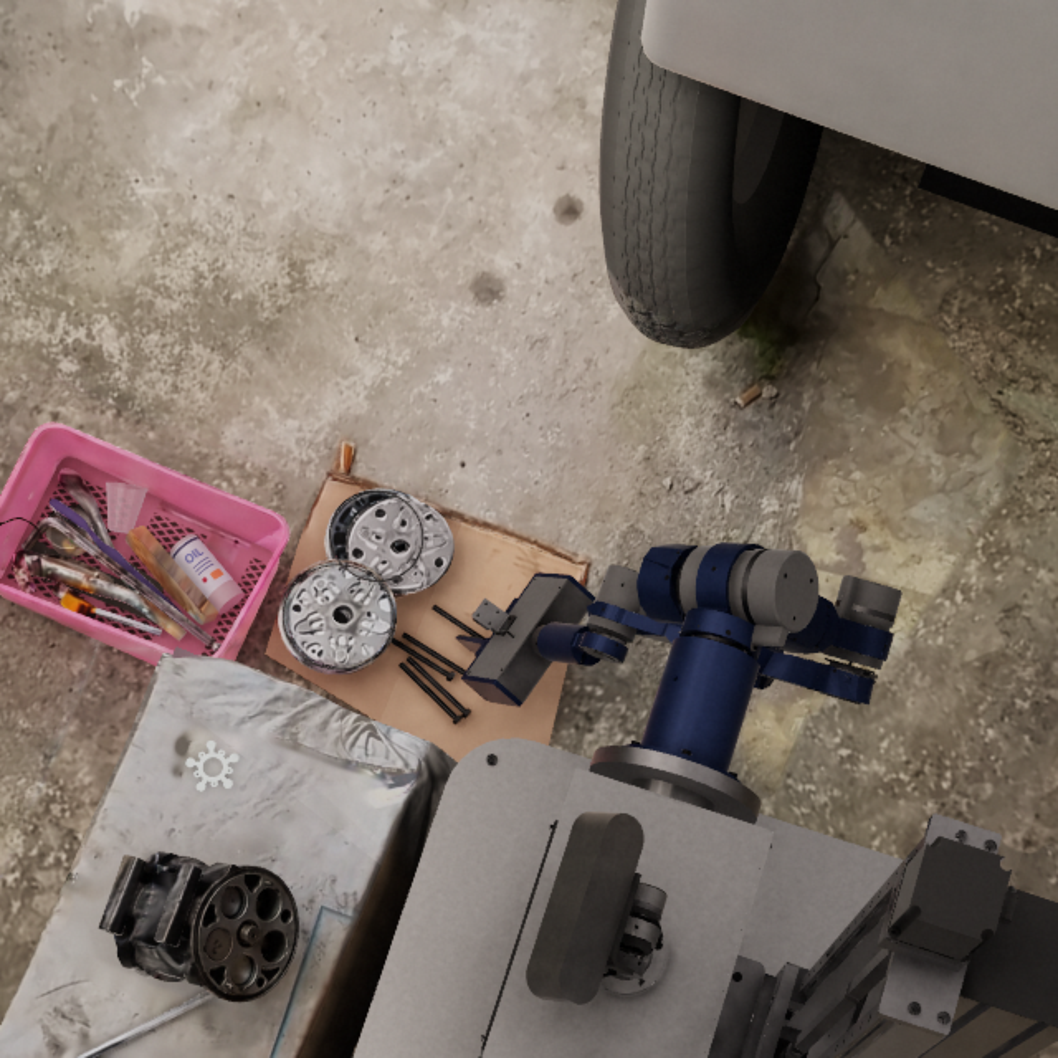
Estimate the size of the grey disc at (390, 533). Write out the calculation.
Physical span ~ 12.5 cm
Edges: (361, 510), (444, 575)
Span in pixels = sqrt((444 - 361)**2 + (575 - 510)**2) = 105 px
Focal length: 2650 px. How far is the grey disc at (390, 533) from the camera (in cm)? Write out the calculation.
Distance from the camera = focal length * physical span / span in pixels = 2650 * 12.5 / 105 = 315.5 cm
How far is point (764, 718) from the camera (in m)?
3.114
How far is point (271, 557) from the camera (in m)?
3.025
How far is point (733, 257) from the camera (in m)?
2.897
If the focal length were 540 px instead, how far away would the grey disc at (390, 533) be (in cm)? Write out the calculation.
Distance from the camera = focal length * physical span / span in pixels = 540 * 12.5 / 105 = 64.3 cm
